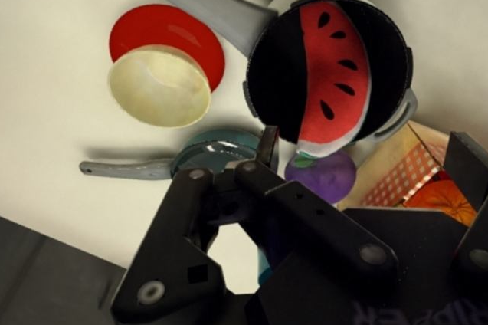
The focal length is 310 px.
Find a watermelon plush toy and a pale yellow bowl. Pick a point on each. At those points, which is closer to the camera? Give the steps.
Watermelon plush toy: at (335, 96), depth ≈ 21.6 cm
Pale yellow bowl: at (154, 75), depth ≈ 28.7 cm
Depths: 21.6 < 28.7
Closer to the camera: watermelon plush toy
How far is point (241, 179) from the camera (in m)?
0.110
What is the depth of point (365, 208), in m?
0.100
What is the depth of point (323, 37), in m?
0.230
